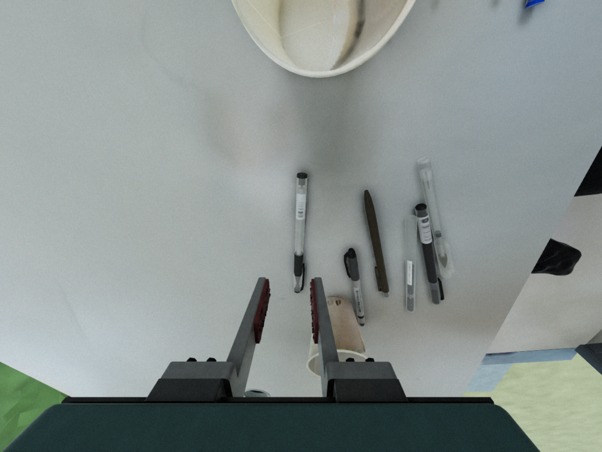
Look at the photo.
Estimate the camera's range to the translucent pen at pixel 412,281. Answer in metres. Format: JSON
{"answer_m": 0.212}

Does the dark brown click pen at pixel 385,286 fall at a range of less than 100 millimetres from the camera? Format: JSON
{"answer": false}

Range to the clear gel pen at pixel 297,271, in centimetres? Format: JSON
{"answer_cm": 21.5}

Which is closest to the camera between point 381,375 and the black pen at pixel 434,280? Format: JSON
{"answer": "point 381,375"}

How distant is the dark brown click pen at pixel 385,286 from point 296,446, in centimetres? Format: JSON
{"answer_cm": 19.8}

